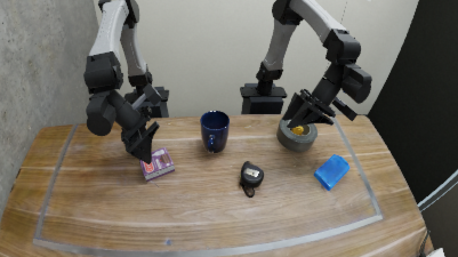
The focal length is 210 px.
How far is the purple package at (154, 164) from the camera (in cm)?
58.4
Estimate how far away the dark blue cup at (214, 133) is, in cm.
62.5
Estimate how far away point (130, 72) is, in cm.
65.8
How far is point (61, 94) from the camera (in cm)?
81.4
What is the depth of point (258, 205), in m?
0.526
